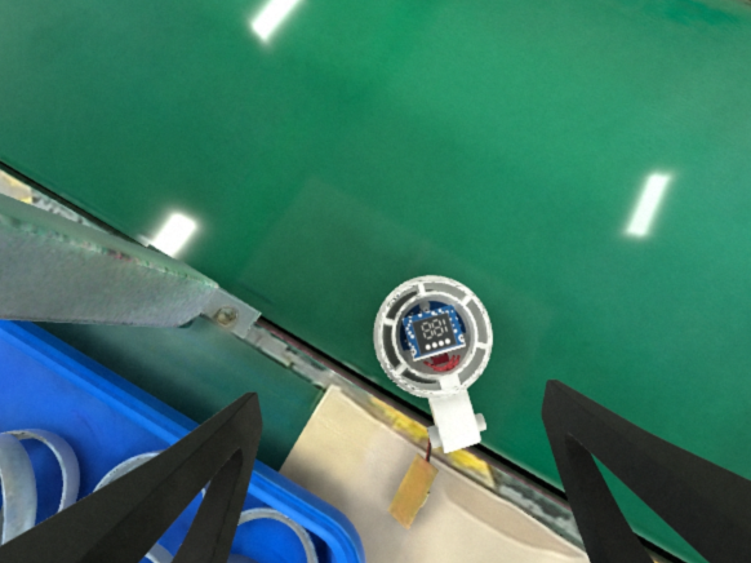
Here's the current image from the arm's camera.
<question>camera image wise should i go up or down to be aiming at the grey metal post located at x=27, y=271</question>
<answer>Up.</answer>
<question>From fingertips to the loose ring located at x=312, y=554, what's the distance? Roughly is fine. Say it as you would aloud.</question>
<answer>Twelve centimetres.</answer>
<question>The spot at x=290, y=421: how far above or below the gripper axis, as the wrist camera sees it? Roughly is fine. Say it as you would aloud.</question>
<answer>Down: eight centimetres.</answer>
<question>After a 10 centimetres push forward along its pointing axis, is the end effector still shy of the white module located at x=422, y=323? True or false?</question>
<answer>False.</answer>
<question>3 centimetres forward along the gripper axis — would that still leave it short of the grey metal post? True or false?</question>
<answer>False.</answer>
<question>what sideways move puts the gripper in line with the grey metal post? Roughly is fine. Say it as you would aloud.</question>
<answer>Left: eleven centimetres.</answer>
<question>If you want to line up with the white module located at x=422, y=323, is it a left or a right move?</question>
<answer>Right.</answer>
<question>Does the end effector have to travel left to line up with the spot at x=290, y=421? True or false?</question>
<answer>True.</answer>
